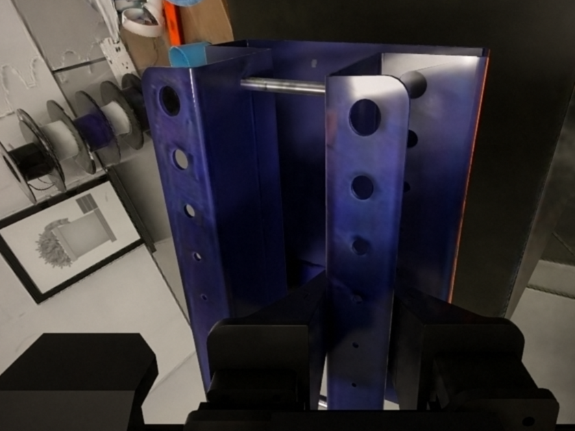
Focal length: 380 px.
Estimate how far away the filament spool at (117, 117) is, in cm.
107.5
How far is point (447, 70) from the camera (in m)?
0.138
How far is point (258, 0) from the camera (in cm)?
35.5
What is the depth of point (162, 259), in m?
1.363
